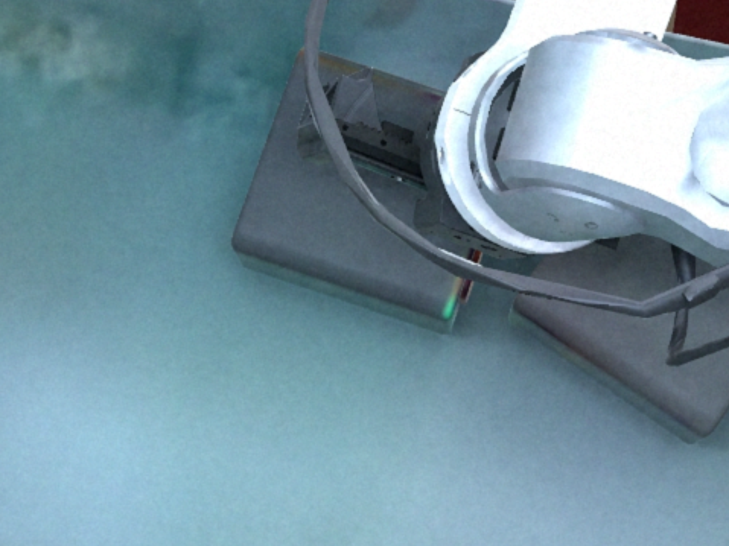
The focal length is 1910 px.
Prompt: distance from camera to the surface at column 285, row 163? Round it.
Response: about 75 centimetres

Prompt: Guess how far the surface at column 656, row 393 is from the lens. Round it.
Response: about 73 centimetres

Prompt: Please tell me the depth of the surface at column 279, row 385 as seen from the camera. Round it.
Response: about 79 centimetres

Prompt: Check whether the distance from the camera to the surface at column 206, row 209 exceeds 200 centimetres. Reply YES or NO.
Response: NO

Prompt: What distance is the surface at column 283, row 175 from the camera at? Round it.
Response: about 75 centimetres

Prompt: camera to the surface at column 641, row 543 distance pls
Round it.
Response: about 78 centimetres

